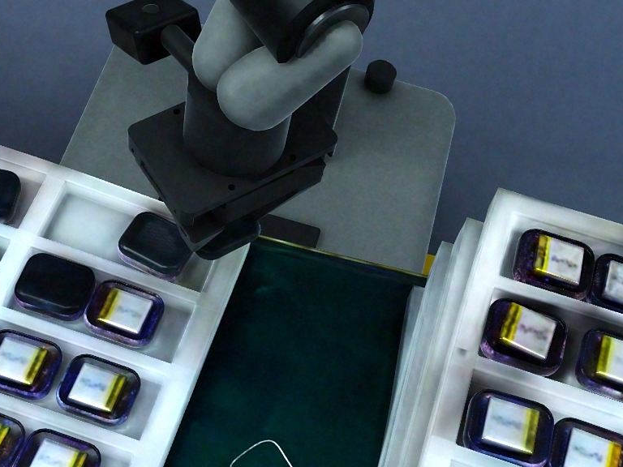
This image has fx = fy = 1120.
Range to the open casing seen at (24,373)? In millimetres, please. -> Roughly 699 mm.
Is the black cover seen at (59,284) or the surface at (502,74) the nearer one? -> The black cover seen at (59,284).
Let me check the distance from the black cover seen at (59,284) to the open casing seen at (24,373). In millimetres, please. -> 64 mm or so.
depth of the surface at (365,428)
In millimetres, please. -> I'd say 736 mm.
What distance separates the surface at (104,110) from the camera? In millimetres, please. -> About 1419 mm from the camera.
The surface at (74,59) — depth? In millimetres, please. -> It's roughly 1699 mm from the lens.
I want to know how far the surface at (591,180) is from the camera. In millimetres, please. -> Maybe 1711 mm.
